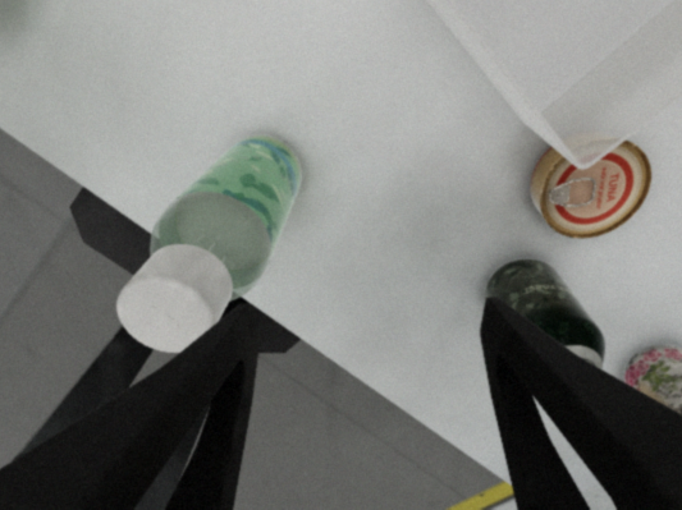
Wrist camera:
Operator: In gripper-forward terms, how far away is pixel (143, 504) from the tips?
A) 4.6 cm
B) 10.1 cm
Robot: B
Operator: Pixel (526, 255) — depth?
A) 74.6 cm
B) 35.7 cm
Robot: B
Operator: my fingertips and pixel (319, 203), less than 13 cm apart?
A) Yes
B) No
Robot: B
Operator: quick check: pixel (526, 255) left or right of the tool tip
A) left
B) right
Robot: B
